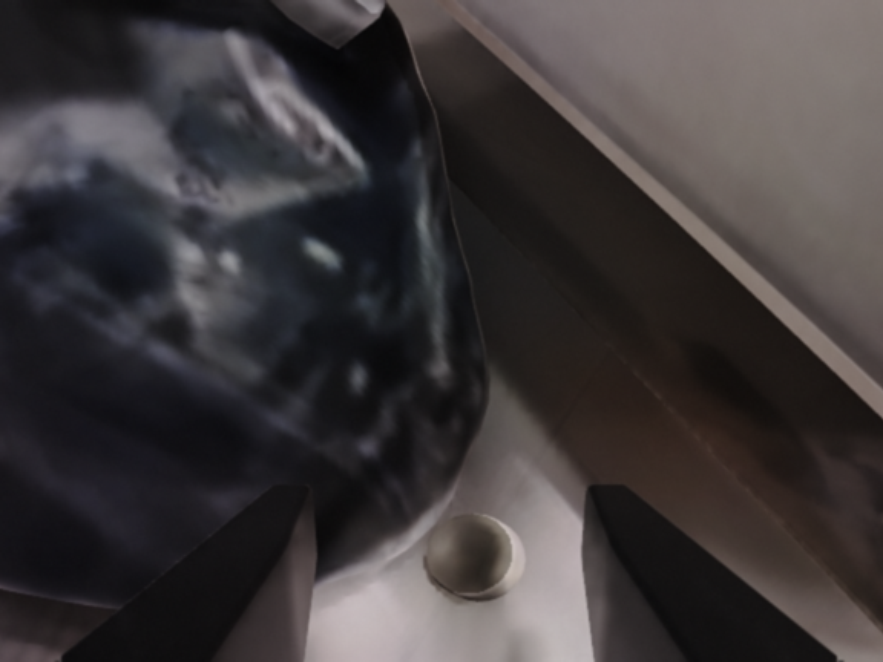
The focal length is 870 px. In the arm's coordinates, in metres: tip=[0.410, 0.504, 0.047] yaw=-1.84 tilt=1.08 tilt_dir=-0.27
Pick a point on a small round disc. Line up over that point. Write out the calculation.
Small round disc: at (456, 547)
Spot straight below the gripper: (449, 646)
Gap right in the picture: about 0.001 m
Gap up in the picture: about 0.015 m
Picture right, in the arm's axes = (cos(yaw), sin(yaw)) = (cos(-1.84), sin(-1.84)) = (-0.266, -0.964)
Picture up, in the arm's axes = (-sin(yaw), cos(yaw)) = (0.964, -0.266)
Move = gap right * picture right + gap up * picture up = 0.001 * (-0.266, -0.964) + 0.015 * (0.964, -0.266) = (0.014, -0.005) m
Target = tip + move = (0.410, 0.504) + (0.014, -0.005) = (0.424, 0.499) m
Length of the move = sqrt(0.014^2 + (-0.005)^2) = 0.015 m
Lined up to begin with (within 0.02 m)? 0.015 < 0.02, so yes
